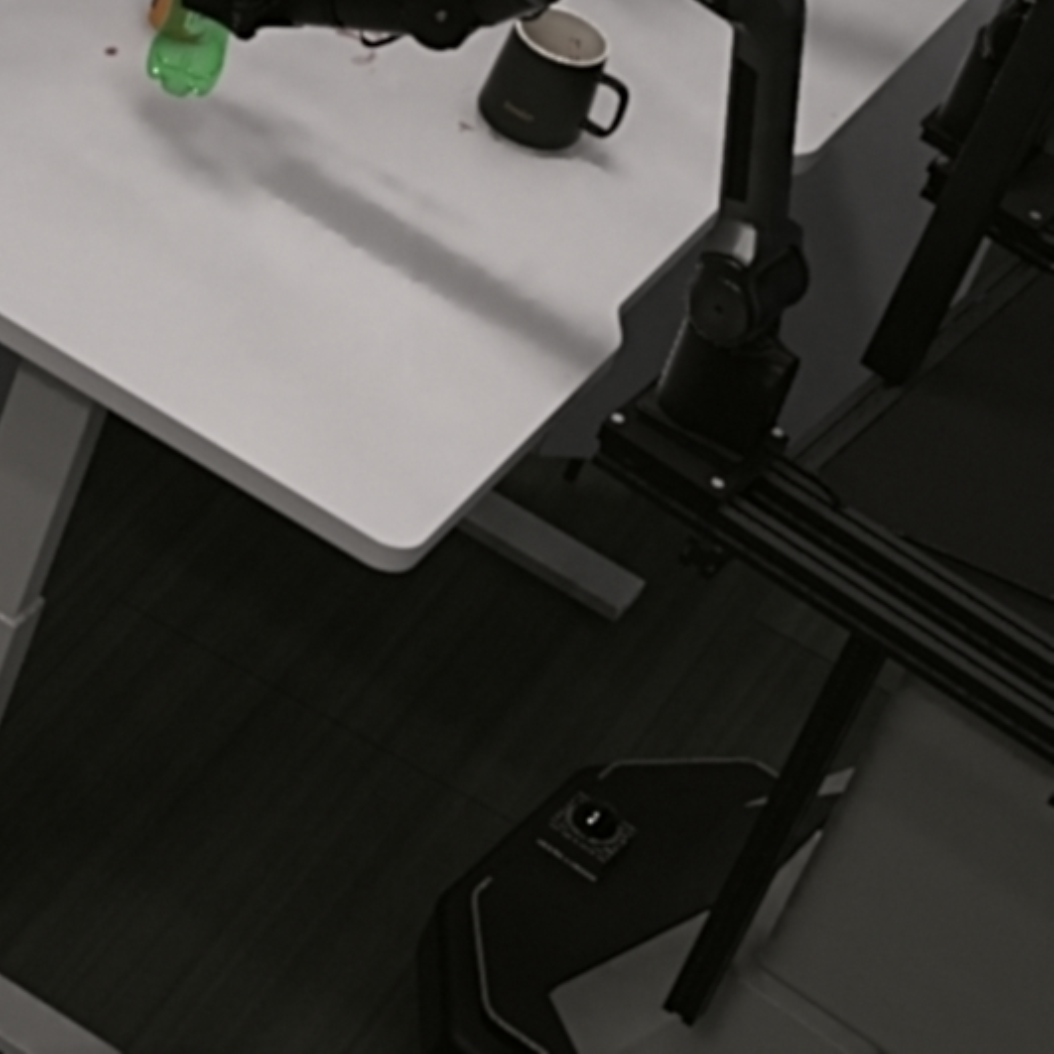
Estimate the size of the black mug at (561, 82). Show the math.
True size ≈ 12.2 cm
Edges: (529, 148), (592, 22)
Size in pixels = √((592 - 529)² + (148 - 22)²) = 141 px
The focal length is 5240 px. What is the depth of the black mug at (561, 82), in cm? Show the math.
Distance = focal length · true size / size in pixels = 5240 · 12.2 / 141 = 453.4 cm
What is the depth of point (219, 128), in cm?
431.1
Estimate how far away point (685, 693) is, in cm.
512.7
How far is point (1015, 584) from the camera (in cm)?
411.7
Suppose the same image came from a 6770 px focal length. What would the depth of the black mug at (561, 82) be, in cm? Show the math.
Distance = focal length · true size / size in pixels = 6770 · 12.2 / 141 = 585.8 cm
